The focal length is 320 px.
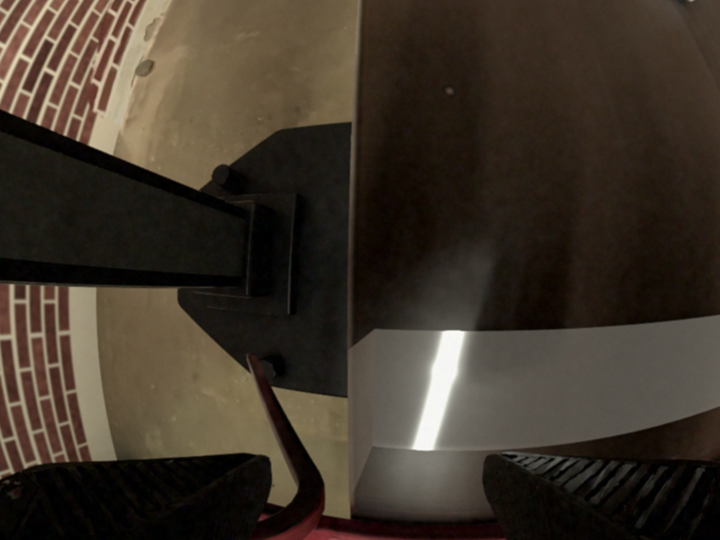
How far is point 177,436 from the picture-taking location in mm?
1040

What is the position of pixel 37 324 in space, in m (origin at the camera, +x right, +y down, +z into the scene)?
(-1.366, 0.245, 0.843)

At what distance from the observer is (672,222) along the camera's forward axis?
0.089m

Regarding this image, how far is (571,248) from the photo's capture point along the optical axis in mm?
101

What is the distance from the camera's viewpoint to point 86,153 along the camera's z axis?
0.749 ft

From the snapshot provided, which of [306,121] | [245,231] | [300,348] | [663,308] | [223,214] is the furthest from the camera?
[306,121]

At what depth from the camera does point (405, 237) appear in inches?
4.55

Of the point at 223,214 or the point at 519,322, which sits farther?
the point at 223,214

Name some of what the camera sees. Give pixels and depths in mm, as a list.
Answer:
- clear tape strip [399,366]: 112 mm

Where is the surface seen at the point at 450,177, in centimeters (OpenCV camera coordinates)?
(3.4, -3.5, 11.3)

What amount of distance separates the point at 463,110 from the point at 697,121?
136mm

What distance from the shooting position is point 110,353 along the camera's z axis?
3.759 feet

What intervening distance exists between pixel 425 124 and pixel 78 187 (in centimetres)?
32.8

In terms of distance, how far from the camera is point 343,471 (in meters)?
0.887

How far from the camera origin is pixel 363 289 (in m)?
0.118

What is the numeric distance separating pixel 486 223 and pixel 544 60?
8.6 cm

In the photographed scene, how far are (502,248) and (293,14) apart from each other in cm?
143.8

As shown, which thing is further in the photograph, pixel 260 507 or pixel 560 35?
pixel 560 35
